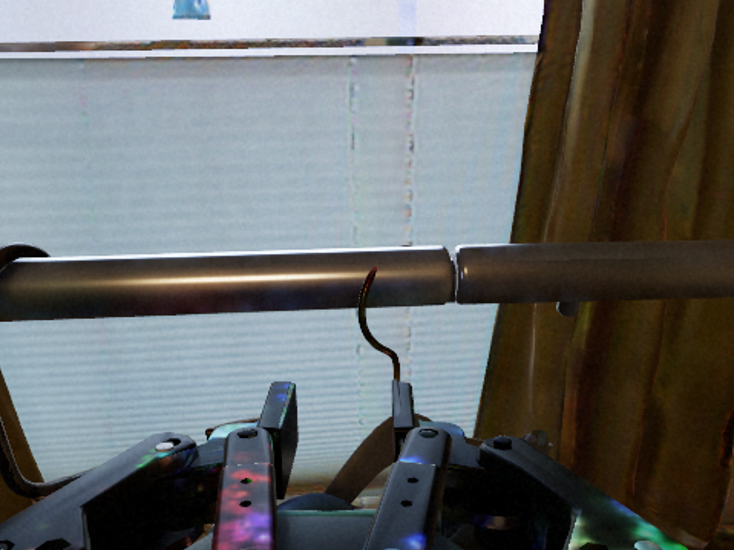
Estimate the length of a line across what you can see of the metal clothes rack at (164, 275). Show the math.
Actual span ~ 2.2 cm
Edges: (419, 245), (420, 306)
Span in pixels = sqrt((420 - 419)**2 + (306 - 245)**2) = 61 px
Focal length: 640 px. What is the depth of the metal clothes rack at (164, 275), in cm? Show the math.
Depth = focal length * actual span / span in pixels = 640 * 2.2 / 61 = 23.1 cm
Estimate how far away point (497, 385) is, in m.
1.224
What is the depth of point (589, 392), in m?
1.161
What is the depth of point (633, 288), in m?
0.239
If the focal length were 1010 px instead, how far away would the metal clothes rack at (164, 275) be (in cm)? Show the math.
Depth = focal length * actual span / span in pixels = 1010 * 2.2 / 61 = 36.4 cm
